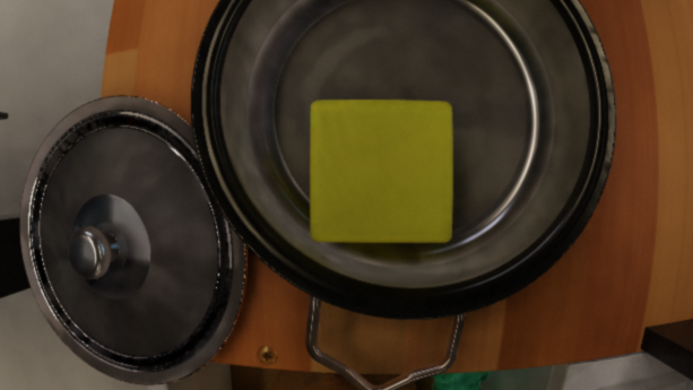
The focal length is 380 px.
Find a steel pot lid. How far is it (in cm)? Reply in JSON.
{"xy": [137, 173], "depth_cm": 10.7}
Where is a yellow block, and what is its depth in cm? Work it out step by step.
Position in the image: (398, 166)
Endpoints: (381, 99), (381, 243)
Size in pixels = 243 - 99 = 144 px
Actual size ~ 2.9 cm
Distance from the camera = focal length * actual size / size in pixels = 380 * 2.9 / 144 = 7.7 cm
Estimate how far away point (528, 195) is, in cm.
9.8
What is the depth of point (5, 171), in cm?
73.7
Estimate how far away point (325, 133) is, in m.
0.074
